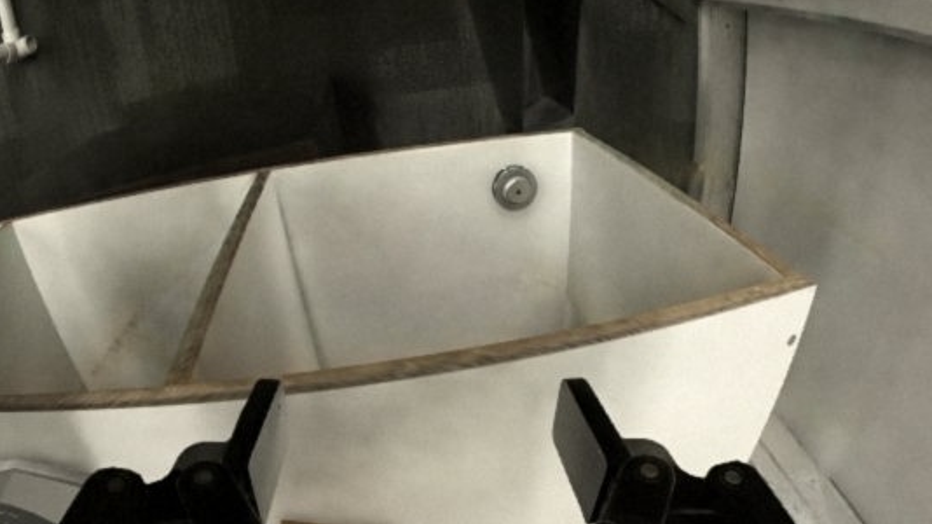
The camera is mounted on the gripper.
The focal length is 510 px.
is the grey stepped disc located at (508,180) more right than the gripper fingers Yes.
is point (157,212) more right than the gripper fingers No.
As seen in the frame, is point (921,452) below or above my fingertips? Below.
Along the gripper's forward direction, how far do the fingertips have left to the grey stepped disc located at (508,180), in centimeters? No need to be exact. 34
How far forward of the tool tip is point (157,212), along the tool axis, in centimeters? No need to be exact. 32
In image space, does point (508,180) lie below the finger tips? No.
